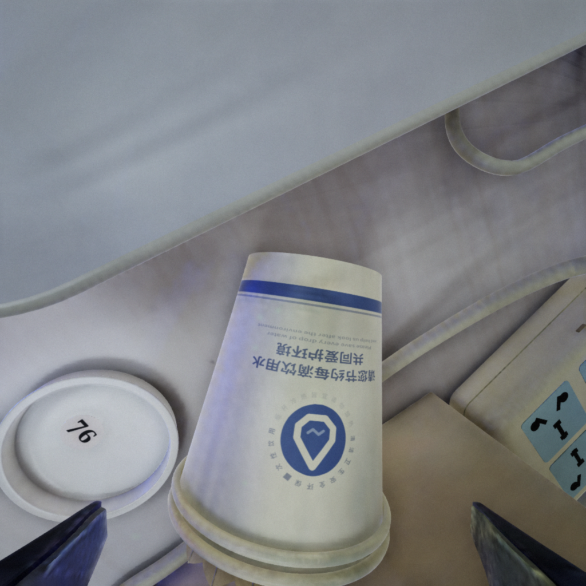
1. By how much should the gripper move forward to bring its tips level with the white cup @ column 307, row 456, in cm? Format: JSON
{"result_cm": 1.3}
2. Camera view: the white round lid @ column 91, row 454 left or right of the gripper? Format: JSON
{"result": "left"}
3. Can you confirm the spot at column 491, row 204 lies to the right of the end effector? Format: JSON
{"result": true}
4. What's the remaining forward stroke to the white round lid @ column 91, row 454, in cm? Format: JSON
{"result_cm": 6.1}
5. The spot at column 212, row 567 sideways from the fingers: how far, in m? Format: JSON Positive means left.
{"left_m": 0.023}
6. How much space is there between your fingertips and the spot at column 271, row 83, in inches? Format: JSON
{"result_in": 4.1}
